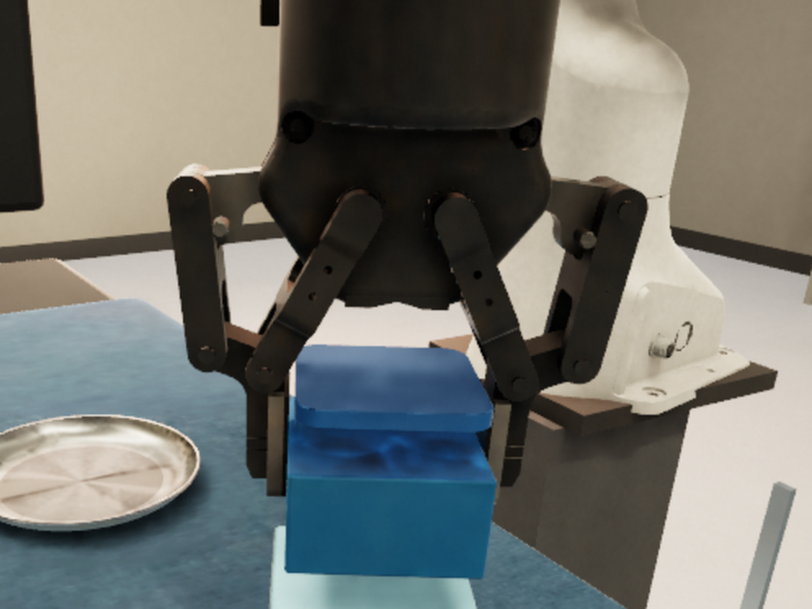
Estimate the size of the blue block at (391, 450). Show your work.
Real size ≈ 7.9 cm
Edges: (388, 576), (395, 346)
Size in the image = √((395 − 388)² + (576 − 346)²) = 230 px
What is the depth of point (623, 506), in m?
0.667
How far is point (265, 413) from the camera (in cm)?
28.1
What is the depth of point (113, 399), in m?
0.629
